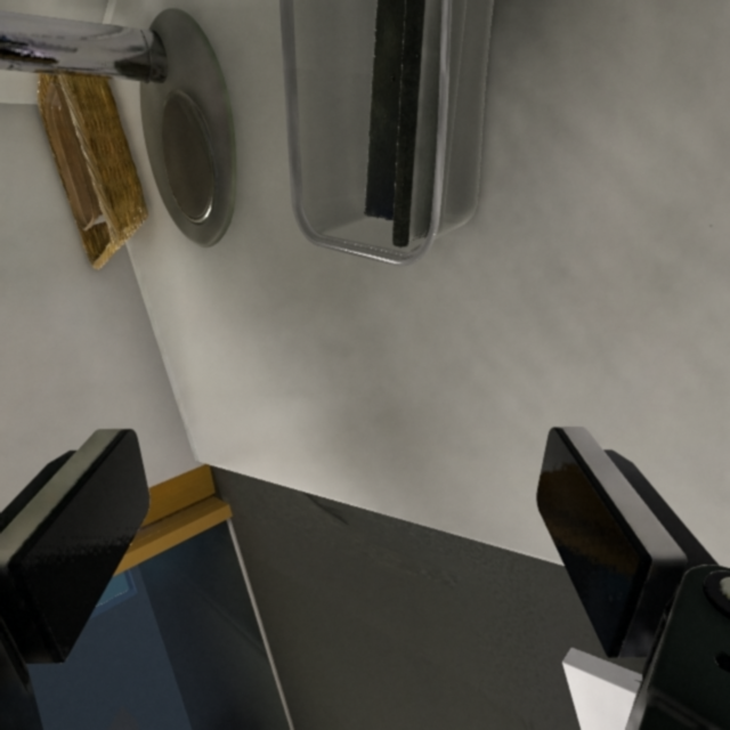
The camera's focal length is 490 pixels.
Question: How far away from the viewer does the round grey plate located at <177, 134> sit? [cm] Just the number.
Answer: 49.4

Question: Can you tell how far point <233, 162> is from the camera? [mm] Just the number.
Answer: 433

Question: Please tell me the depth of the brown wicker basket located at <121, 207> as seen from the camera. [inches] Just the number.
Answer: 23.9

